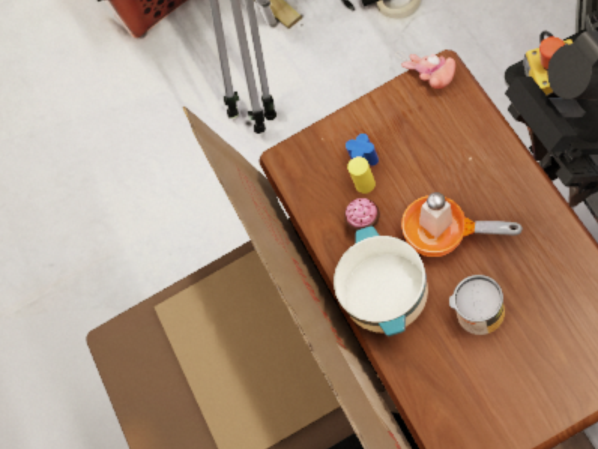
**Depth-wise, the brown cardboard at pixel column 283, row 368 or the surface at column 319, row 47: which comes first?
(A) the surface at column 319, row 47
(B) the brown cardboard at pixel column 283, row 368**
B

**Depth-wise, the surface at column 259, row 111 or the orange toy frying pan at pixel column 425, row 244: which comes first?
(A) the surface at column 259, row 111
(B) the orange toy frying pan at pixel column 425, row 244**
B

**Depth-wise, the surface at column 564, row 203 or the surface at column 365, row 440: which comes first?
(A) the surface at column 365, row 440
(B) the surface at column 564, row 203**
A

**Depth-wise, the surface at column 24, row 422 or the pink cupcake at pixel column 364, row 209: which comes first?
(A) the surface at column 24, row 422
(B) the pink cupcake at pixel column 364, row 209**
B

**Depth-wise, the surface at column 413, row 204 or the surface at column 131, row 33: which comes first?
(A) the surface at column 131, row 33
(B) the surface at column 413, row 204**
B

